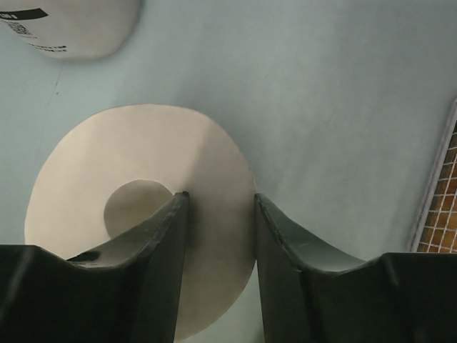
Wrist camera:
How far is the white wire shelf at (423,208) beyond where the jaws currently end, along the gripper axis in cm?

5.9

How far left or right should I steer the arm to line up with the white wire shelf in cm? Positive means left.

-16.2

